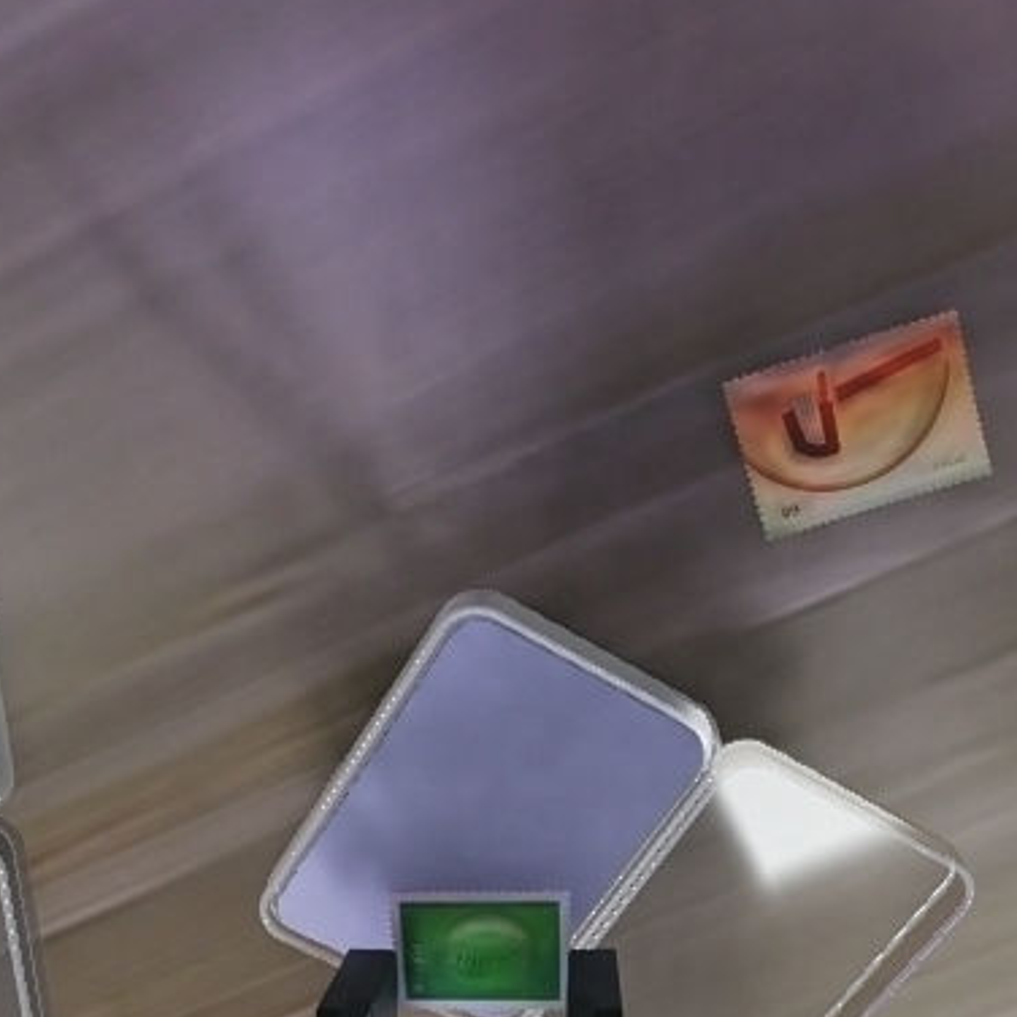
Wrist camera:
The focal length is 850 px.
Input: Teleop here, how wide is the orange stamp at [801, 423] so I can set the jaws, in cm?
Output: 3.9 cm
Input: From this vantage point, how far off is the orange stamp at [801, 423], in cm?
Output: 14.5 cm
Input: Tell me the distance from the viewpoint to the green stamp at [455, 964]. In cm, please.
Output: 14.4 cm
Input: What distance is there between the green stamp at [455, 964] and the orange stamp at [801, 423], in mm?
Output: 108 mm
